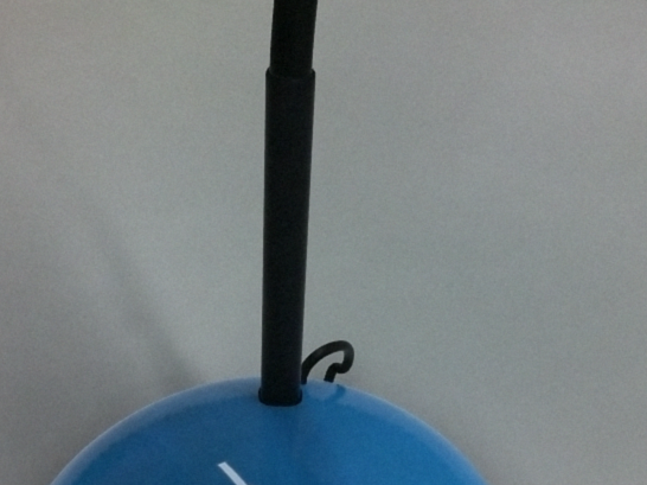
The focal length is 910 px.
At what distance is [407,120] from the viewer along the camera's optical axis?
0.482 meters

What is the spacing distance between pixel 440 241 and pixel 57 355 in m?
0.166

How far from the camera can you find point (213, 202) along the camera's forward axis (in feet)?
1.392

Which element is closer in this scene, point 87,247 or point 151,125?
point 87,247

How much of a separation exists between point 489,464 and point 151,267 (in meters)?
0.168

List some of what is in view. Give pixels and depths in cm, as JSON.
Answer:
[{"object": "blue lamp", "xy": [260, 478], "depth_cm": 23.7}]

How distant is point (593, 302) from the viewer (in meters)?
0.357

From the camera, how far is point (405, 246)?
391 mm

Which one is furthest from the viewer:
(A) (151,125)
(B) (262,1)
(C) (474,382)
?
(B) (262,1)

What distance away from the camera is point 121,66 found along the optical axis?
1.799 feet

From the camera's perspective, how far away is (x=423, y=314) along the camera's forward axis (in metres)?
0.354

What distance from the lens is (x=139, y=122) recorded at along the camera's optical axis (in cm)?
49.0

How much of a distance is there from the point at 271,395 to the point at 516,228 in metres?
0.174

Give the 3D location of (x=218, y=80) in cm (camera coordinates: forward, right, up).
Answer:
(52.9, -6.1, 9.4)

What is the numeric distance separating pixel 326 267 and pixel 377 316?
0.038 meters

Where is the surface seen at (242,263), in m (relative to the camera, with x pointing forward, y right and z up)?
(0.385, -0.034, -0.009)

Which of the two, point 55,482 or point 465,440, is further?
point 465,440

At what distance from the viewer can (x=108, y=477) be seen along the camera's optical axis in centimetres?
25.0
